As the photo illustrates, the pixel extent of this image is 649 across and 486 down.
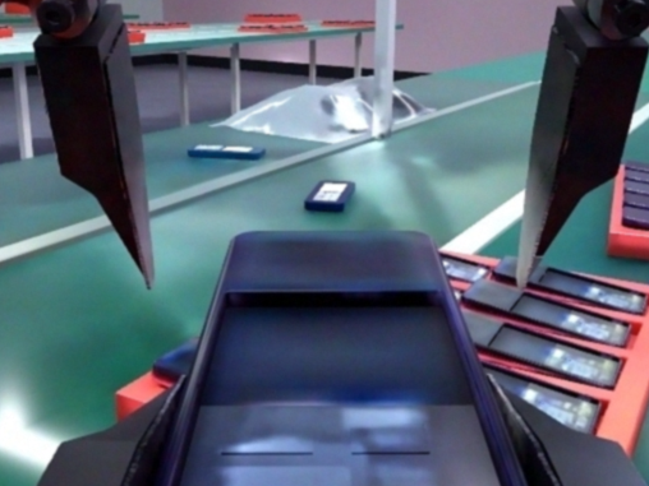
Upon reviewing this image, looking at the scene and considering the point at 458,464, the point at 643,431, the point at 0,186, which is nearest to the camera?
the point at 458,464

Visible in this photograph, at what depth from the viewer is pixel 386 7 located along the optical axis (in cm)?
143.2

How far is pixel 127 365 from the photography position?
0.611m

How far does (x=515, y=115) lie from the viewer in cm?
184.1

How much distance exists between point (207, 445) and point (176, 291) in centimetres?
64.3

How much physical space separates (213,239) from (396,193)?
12.59 inches

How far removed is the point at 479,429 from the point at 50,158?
1.281m

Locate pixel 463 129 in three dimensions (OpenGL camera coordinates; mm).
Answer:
(286, 235, -1648)

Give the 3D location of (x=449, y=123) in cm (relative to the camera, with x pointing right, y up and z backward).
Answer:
(26.9, 25.9, -172.5)

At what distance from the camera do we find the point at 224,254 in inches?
34.00

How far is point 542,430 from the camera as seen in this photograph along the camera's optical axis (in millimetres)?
117

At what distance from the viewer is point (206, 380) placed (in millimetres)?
145

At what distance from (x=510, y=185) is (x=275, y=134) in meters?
0.529

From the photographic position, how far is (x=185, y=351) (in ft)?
1.760

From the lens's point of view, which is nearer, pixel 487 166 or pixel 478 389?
pixel 478 389

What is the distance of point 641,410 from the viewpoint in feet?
1.661

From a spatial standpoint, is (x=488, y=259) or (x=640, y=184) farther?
(x=640, y=184)

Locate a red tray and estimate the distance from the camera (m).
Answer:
[636, 245], 0.847 m
